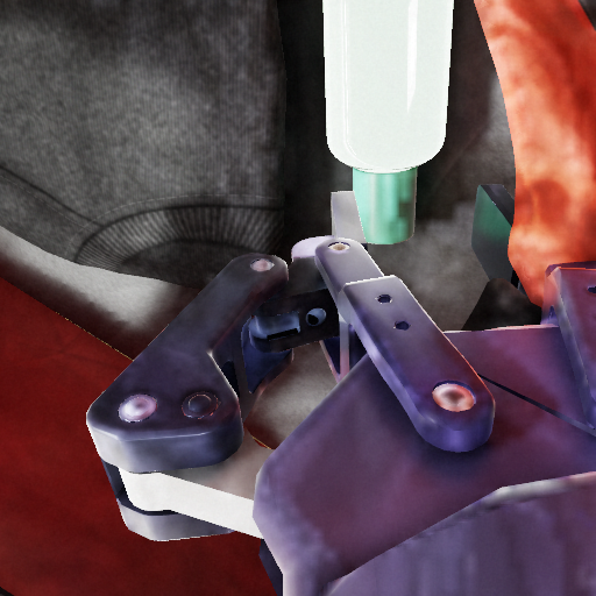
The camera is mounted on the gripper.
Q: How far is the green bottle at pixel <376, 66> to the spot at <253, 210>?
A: 6.3 cm
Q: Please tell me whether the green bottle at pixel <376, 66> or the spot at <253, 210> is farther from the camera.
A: the spot at <253, 210>
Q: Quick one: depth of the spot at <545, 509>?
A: 4.2 cm
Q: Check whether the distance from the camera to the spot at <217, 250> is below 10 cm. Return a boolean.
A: false
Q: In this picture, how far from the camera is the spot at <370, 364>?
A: 9.4 cm
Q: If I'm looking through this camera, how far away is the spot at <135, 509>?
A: 9.0 cm
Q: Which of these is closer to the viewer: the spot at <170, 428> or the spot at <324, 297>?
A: the spot at <170, 428>
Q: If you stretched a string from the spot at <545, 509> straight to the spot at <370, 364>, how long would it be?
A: 5.3 cm
